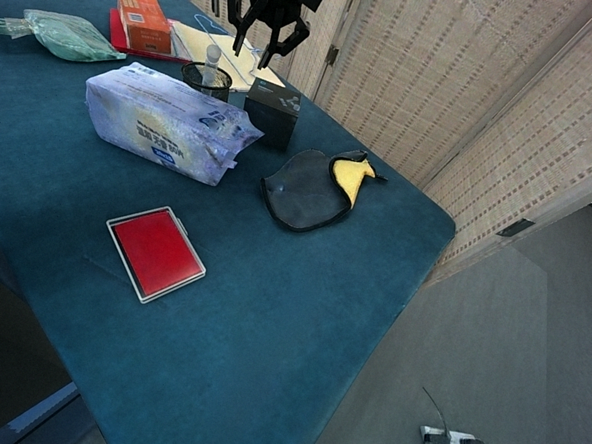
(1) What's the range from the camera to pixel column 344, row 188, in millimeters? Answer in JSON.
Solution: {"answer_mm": 539}
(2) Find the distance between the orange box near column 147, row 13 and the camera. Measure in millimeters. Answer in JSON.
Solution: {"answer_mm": 620}
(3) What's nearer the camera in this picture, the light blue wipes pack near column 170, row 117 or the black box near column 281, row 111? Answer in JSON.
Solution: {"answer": "light blue wipes pack"}
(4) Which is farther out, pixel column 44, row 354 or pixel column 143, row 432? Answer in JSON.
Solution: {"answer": "pixel column 44, row 354"}
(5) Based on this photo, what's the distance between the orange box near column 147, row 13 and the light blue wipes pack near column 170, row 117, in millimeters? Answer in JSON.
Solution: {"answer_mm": 455}
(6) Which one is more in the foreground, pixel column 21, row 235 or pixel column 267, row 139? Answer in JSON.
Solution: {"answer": "pixel column 21, row 235"}
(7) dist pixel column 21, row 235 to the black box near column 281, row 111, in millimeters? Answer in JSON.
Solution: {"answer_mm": 432}
